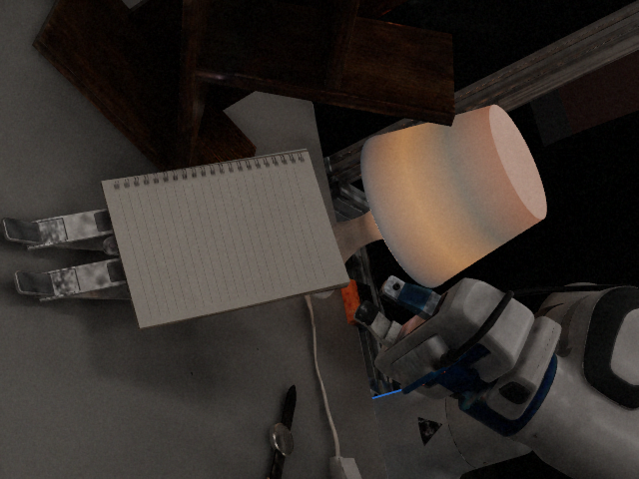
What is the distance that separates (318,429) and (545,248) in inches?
43.81

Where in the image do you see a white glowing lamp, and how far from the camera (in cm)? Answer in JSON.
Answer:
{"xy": [465, 195], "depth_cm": 100.6}

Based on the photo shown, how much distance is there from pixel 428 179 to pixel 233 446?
347 mm

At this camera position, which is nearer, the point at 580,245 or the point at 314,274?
the point at 314,274

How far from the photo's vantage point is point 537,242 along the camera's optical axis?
2045 millimetres

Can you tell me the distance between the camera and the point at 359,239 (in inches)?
44.52

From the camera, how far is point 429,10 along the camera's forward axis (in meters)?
1.480

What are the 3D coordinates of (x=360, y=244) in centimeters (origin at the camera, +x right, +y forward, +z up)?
(5.0, 113.7, -0.7)

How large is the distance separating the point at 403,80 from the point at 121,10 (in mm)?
319

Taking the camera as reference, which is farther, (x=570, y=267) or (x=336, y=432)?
(x=570, y=267)

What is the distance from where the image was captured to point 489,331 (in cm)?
75.6

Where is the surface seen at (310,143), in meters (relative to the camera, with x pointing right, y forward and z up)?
(-0.013, 1.304, 0.132)

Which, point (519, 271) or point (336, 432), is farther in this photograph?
point (519, 271)

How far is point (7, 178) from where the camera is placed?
2.593ft

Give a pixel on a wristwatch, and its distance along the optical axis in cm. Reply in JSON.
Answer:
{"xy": [280, 449], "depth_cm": 95.7}

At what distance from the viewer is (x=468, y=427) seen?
3.940ft

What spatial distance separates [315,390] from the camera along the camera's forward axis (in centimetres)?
107.2

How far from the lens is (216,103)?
108.8cm

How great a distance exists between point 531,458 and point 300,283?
1.265 meters

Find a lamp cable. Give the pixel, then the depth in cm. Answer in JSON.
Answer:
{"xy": [336, 446], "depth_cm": 104.3}
